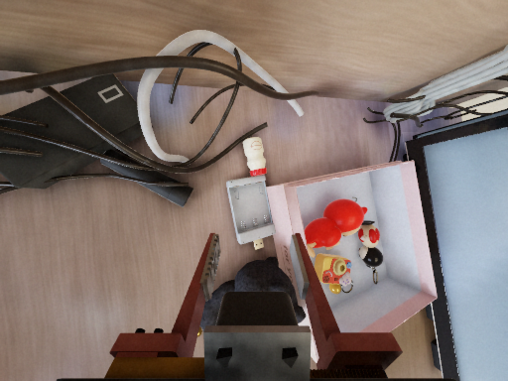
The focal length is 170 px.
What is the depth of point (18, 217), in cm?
15.0
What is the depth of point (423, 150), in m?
0.29
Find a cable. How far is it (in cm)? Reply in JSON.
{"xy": [37, 80], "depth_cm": 9.3}
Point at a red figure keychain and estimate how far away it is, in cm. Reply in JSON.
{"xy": [348, 217], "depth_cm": 21.3}
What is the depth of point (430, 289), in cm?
24.4
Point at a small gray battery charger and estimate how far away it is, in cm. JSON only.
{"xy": [247, 199], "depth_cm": 21.4}
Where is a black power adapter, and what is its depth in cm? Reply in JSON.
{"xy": [53, 158], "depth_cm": 13.7}
